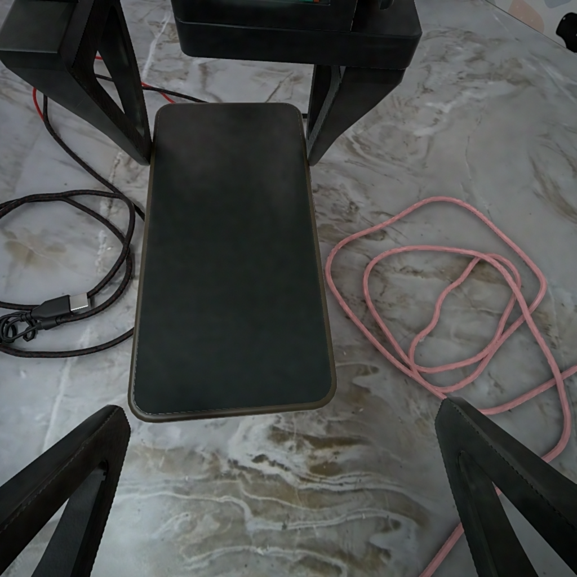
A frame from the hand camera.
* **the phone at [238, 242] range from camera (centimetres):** 14.7
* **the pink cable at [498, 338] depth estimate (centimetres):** 25.5
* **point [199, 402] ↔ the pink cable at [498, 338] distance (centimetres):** 23.2
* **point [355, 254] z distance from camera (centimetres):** 28.3
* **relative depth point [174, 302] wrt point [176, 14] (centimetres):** 4.7
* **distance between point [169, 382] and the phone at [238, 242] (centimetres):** 6.3
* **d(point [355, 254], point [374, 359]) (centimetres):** 8.7
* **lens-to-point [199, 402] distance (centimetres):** 12.1
